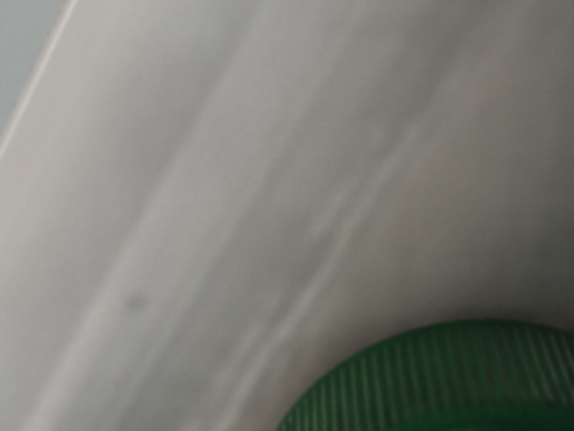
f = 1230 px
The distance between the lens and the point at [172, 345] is 105 millimetres.
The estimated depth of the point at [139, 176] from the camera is 99 millimetres.
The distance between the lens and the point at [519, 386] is 92 millimetres.
